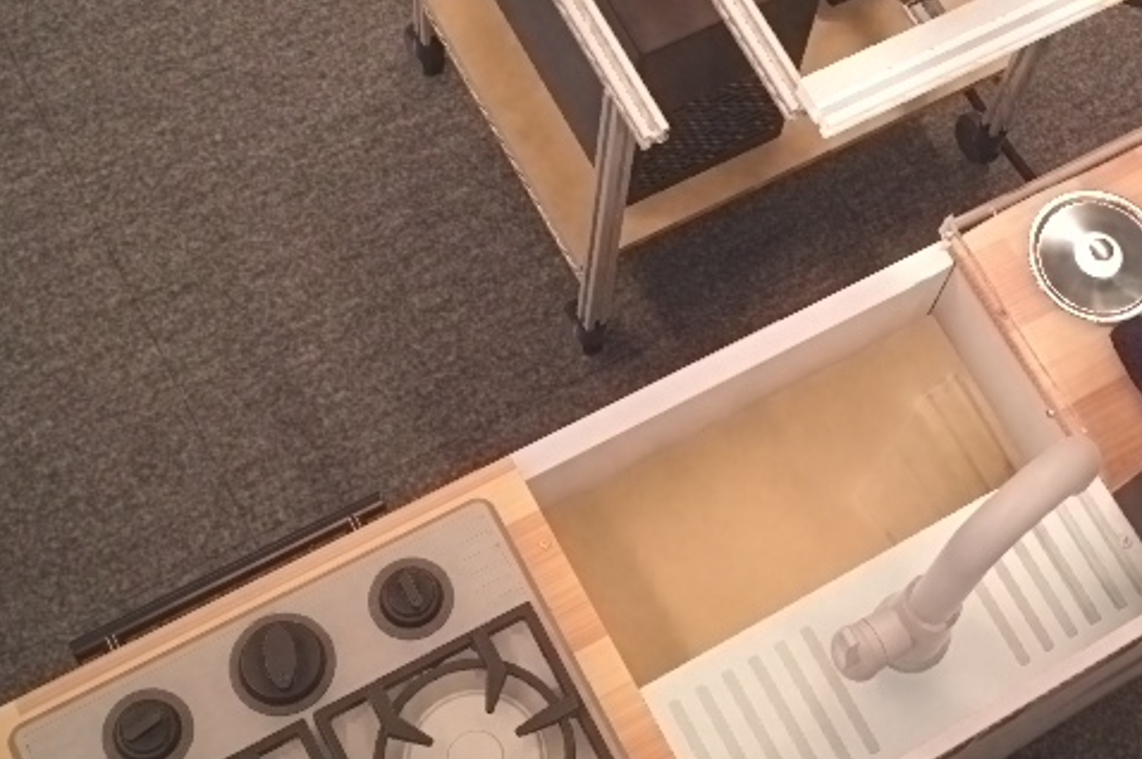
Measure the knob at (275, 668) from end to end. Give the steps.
Actual size ~ 4.6 cm
Endpoints: (250, 694), (312, 632)
Apparent size = sqrt((312 - 250)**2 + (694 - 632)**2) = 88 px
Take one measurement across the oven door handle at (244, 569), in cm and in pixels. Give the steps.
Actual size ~ 19.7 cm
Endpoints: (74, 654), (384, 501)
Apparent size = sqrt((384 - 74)**2 + (654 - 501)**2) = 346 px
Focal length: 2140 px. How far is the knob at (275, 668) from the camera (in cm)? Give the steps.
Distance = focal length * actual size / apparent size = 2140 * 4.6 / 88 = 111.9 cm
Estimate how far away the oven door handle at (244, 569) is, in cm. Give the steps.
Distance = focal length * actual size / apparent size = 2140 * 19.7 / 346 = 121.8 cm
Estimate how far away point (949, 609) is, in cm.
118.4
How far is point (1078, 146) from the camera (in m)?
2.052
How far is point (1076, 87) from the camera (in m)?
2.080
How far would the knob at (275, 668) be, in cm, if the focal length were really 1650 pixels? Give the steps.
Distance = focal length * actual size / apparent size = 1650 * 4.6 / 88 = 86.2 cm
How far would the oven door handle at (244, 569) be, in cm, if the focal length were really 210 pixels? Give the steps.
Distance = focal length * actual size / apparent size = 210 * 19.7 / 346 = 12.0 cm
